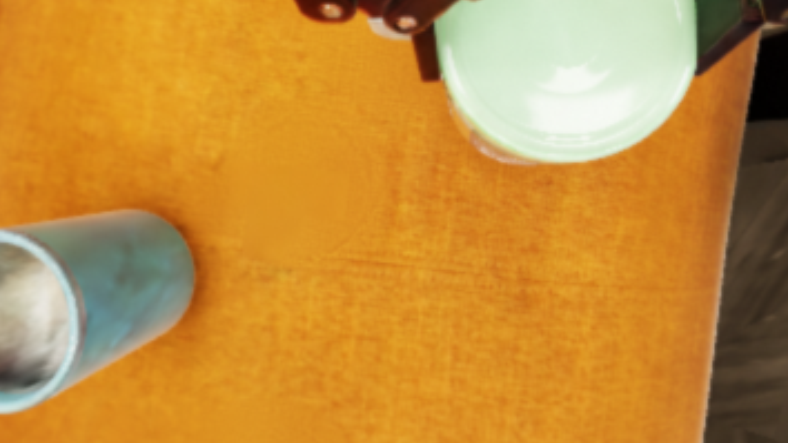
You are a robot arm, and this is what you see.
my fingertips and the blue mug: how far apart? 304 millimetres.
